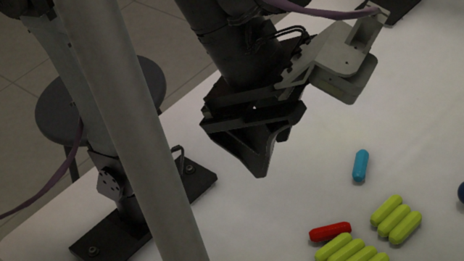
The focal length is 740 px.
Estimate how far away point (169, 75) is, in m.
2.553
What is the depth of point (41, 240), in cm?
102.1
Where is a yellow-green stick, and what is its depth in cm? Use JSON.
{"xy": [391, 205], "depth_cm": 91.7}
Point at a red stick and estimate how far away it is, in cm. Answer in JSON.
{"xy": [315, 235], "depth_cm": 90.8}
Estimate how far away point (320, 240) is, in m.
0.910
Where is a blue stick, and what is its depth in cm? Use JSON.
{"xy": [361, 154], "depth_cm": 99.2}
